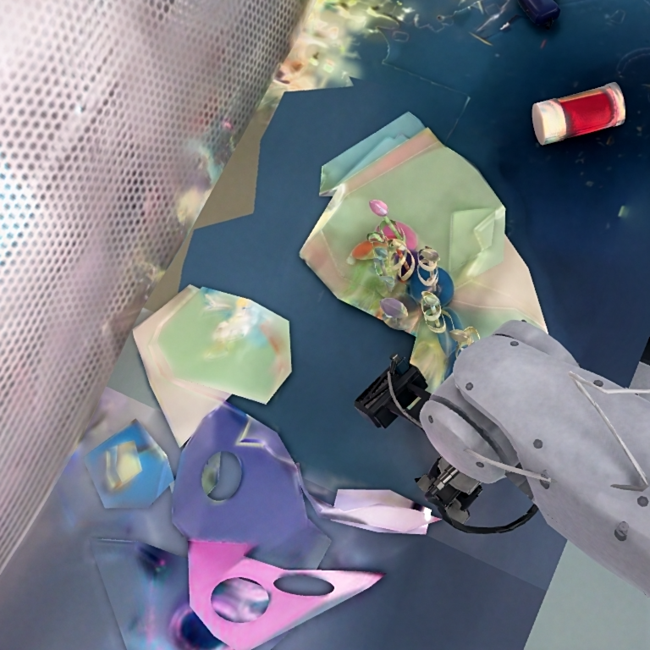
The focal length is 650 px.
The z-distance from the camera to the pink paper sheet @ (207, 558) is 724 mm.
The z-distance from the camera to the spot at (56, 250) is 668 mm.
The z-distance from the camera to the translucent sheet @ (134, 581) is 738 mm.
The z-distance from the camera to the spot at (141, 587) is 734 mm.
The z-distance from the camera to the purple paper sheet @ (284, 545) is 716 mm.
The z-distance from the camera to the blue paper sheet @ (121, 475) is 778 mm.
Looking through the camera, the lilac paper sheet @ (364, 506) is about 713 mm away.
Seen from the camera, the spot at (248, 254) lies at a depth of 836 mm.
